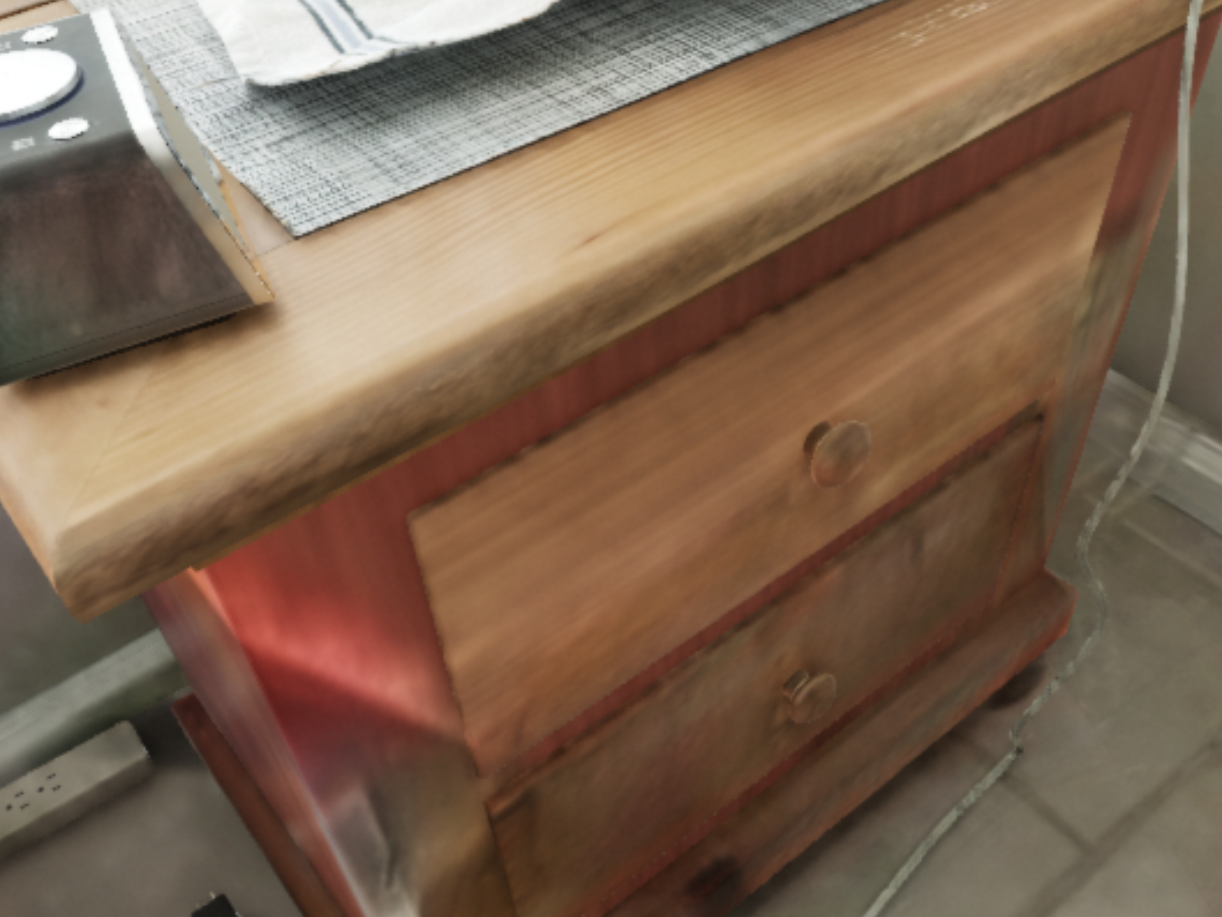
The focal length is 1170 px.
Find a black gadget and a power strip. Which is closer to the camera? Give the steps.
Black gadget: pixel (26, 153), depth ≈ 30.4 cm
Power strip: pixel (56, 802), depth ≈ 94.0 cm
Comparison: 30.4 < 94.0
Answer: black gadget
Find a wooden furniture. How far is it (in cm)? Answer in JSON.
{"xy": [828, 668], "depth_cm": 75.3}
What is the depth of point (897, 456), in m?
0.645
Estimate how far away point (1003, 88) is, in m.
0.452
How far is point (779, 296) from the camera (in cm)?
50.1
